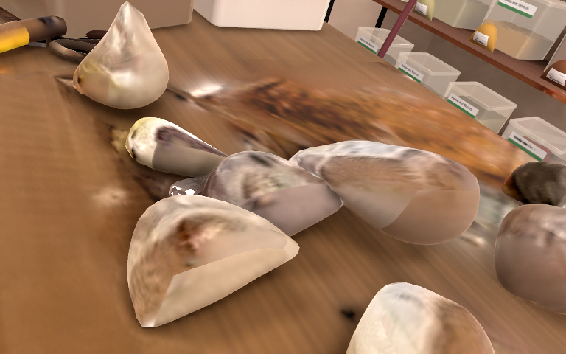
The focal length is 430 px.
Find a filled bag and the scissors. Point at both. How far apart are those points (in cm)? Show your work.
Filled bag: pixel (117, 74), depth ≈ 29.6 cm
Scissors: pixel (60, 43), depth ≈ 38.3 cm
Offset across the image ≈ 9.7 cm
Depth offset = 38.3 - 29.6 = 8.7 cm
Straight-line distance = sqrt(offset across the image^2 + depth offset^2) = sqrt(9.7^2 + 8.7^2) = 13.0 cm
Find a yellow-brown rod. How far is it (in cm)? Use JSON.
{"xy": [18, 34], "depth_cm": 35.2}
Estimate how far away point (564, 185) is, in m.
0.348
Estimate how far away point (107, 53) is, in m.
0.301
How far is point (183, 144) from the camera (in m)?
0.275
